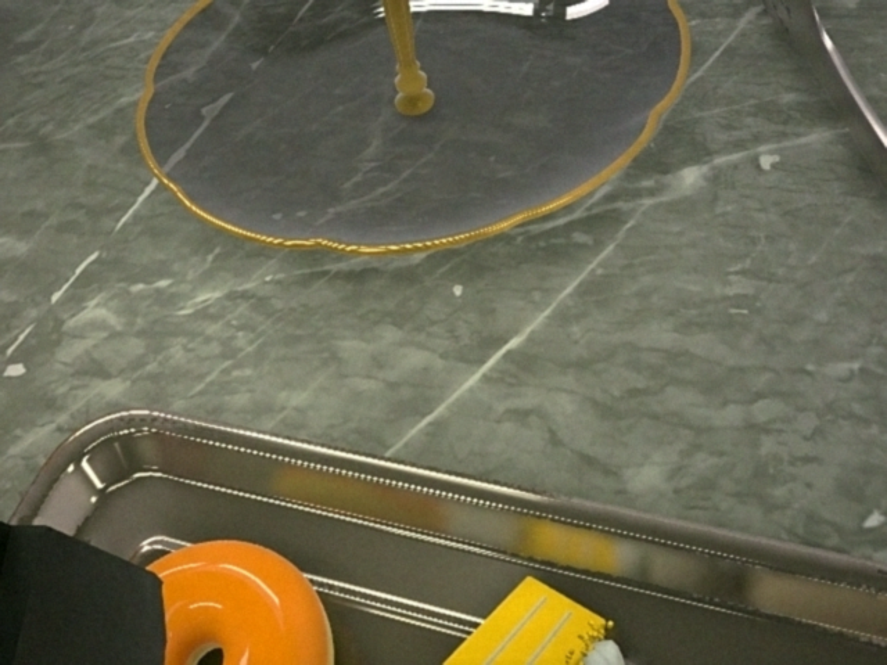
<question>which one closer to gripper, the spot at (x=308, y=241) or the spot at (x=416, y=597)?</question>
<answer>spot at (x=416, y=597)</answer>
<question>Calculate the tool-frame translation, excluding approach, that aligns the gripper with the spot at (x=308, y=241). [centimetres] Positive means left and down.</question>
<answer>(+6.1, +1.2)</answer>
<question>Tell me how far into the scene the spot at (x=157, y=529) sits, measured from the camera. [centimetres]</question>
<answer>27.0</answer>
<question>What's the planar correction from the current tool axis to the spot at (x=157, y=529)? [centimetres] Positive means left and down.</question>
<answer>(+10.8, +9.8)</answer>
